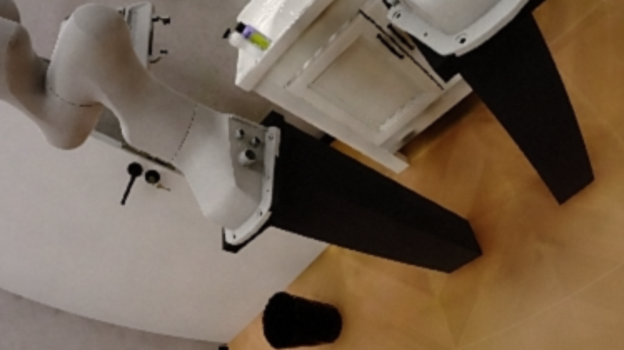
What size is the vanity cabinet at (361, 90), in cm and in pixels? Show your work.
Real size ≈ 31.8 cm
Edges: (333, 118), (402, 50)
Size in the image = √((402 - 333)² + (118 - 50)²) = 97 px
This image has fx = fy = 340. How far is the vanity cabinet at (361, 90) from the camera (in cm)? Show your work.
Distance from the camera = focal length · real size / size in the image = 340 · 31.8 / 97 = 111.5 cm
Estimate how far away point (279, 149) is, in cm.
54.3
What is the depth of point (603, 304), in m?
0.678
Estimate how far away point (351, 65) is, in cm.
100.0
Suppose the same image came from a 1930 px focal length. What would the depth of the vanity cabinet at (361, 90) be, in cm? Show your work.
Distance from the camera = focal length · real size / size in the image = 1930 · 31.8 / 97 = 632.7 cm
